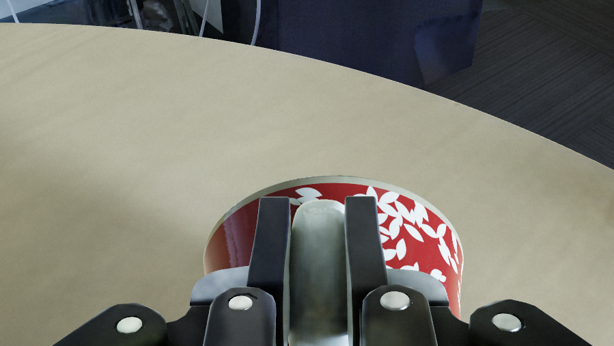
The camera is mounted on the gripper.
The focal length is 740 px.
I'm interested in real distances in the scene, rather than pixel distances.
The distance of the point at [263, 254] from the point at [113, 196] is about 9.2 in.
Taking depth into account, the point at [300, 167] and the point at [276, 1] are 37.4 in apart.
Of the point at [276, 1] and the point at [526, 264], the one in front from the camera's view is the point at [526, 264].
